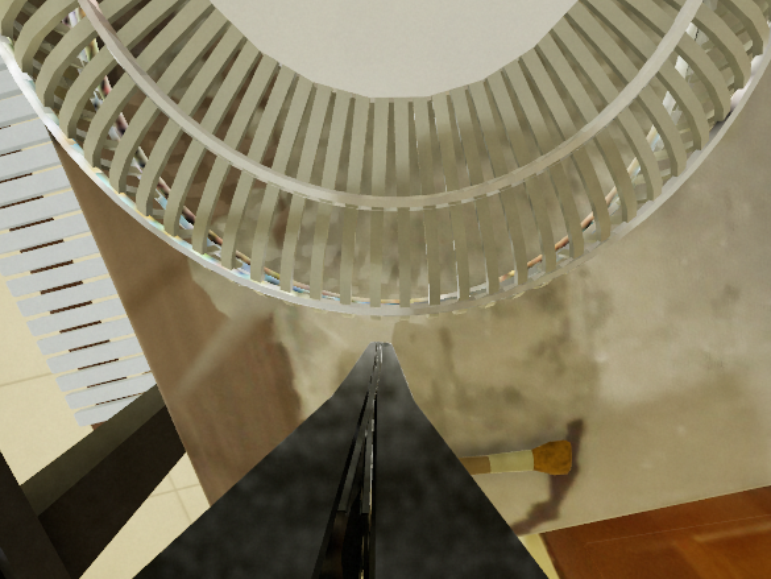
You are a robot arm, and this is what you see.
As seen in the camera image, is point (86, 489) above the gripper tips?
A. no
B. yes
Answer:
A
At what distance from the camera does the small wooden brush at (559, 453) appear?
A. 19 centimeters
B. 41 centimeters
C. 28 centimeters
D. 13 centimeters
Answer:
D
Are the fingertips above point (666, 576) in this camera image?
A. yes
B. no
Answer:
A
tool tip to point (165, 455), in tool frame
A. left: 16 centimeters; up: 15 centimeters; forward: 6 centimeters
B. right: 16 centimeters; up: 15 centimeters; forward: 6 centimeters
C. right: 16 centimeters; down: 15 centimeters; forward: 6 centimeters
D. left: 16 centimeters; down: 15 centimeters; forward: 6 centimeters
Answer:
D
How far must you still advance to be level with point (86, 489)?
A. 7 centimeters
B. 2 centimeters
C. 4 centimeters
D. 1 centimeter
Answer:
B
